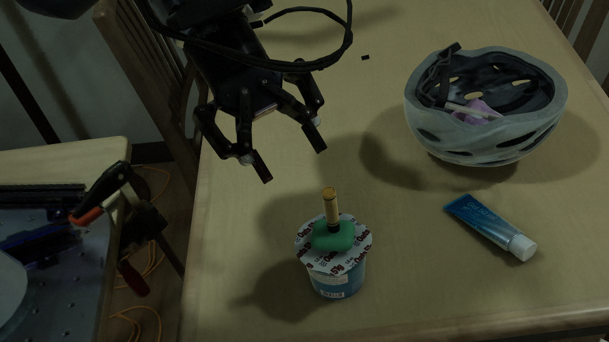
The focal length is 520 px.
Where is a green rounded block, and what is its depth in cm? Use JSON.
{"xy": [326, 243], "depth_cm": 63.2}
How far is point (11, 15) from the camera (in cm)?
156.4
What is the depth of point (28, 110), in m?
1.552
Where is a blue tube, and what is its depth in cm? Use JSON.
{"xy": [465, 208], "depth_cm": 78.6}
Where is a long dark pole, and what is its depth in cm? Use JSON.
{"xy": [6, 68], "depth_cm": 145.1}
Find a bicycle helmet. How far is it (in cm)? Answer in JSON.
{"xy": [423, 100], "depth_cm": 80.1}
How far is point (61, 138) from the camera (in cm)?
190.9
